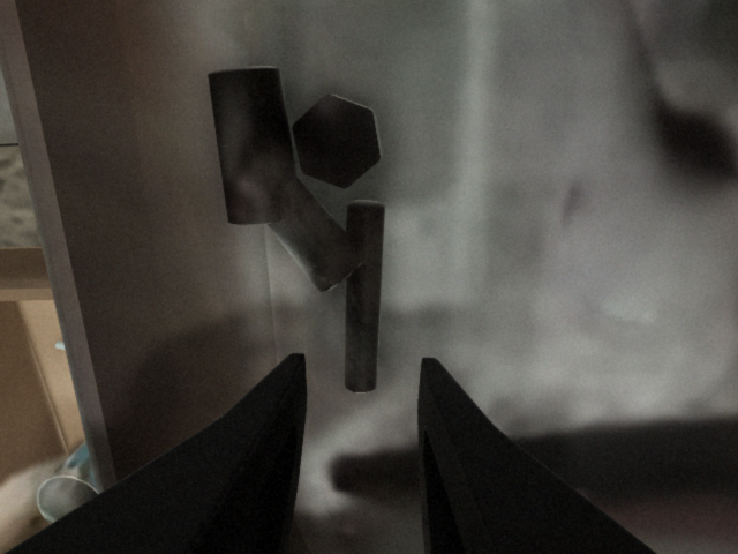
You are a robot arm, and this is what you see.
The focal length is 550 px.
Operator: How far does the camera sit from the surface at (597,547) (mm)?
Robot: About 53 mm.
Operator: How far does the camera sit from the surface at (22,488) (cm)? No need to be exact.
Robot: Depth: 82 cm.
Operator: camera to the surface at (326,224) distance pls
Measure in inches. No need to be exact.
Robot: I'd estimate 4 in.
